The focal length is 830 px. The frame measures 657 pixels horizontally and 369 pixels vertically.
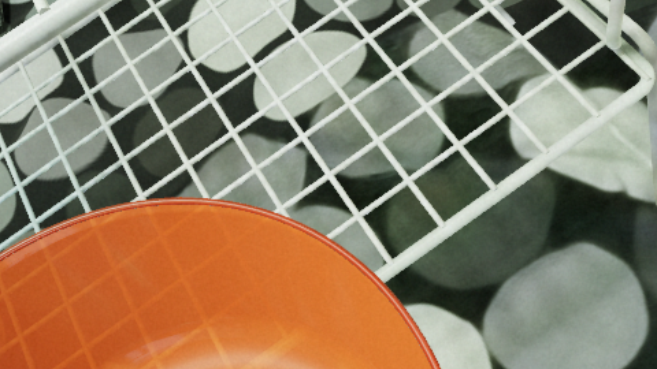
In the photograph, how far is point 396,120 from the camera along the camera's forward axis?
56.5 centimetres

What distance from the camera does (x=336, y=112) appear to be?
395 mm

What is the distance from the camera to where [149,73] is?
692 mm

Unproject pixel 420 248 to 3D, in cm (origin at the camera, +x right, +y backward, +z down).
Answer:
(3.9, -34.7, 2.7)

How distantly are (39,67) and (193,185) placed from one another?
19.1cm

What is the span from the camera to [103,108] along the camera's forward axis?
696 millimetres

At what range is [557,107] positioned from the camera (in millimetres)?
530

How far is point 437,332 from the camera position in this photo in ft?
1.666

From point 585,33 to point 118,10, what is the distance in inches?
15.71

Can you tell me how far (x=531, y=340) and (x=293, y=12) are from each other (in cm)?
32.8

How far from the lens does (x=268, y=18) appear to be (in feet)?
2.218

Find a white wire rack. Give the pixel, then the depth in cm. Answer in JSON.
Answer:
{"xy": [497, 193], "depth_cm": 34.6}

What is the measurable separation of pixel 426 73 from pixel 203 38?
0.698 ft

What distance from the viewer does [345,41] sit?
636mm

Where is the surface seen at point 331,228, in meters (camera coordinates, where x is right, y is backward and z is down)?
(0.003, -0.537, 0.029)
